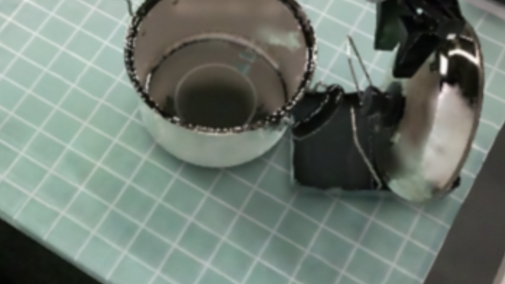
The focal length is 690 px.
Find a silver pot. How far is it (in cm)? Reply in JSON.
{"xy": [168, 70], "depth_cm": 94.8}
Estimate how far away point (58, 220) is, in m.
0.871
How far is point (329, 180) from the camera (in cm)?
87.7
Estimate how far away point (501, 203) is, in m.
1.639
